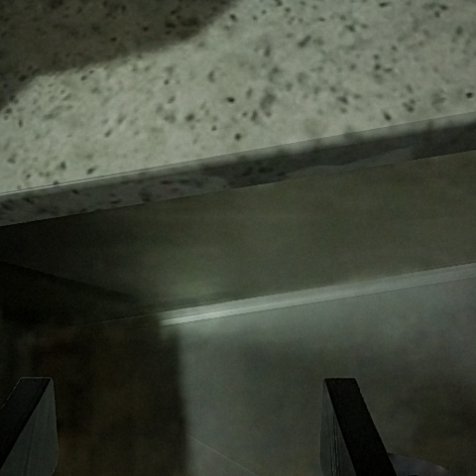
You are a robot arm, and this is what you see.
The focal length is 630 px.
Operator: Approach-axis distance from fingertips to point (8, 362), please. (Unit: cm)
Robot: About 19.0 centimeters along the axis.
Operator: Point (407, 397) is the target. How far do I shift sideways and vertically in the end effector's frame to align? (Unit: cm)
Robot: To line the gripper up with point (407, 397) in its own frame, it should move 10.5 centimeters to the right and 8.9 centimeters down.
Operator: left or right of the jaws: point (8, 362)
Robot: My answer: left.
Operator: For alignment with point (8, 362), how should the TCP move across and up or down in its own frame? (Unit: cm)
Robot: It's 11.0 centimeters to the left and 8.2 centimeters down in the gripper's frame.
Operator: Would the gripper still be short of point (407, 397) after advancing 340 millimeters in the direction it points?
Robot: no
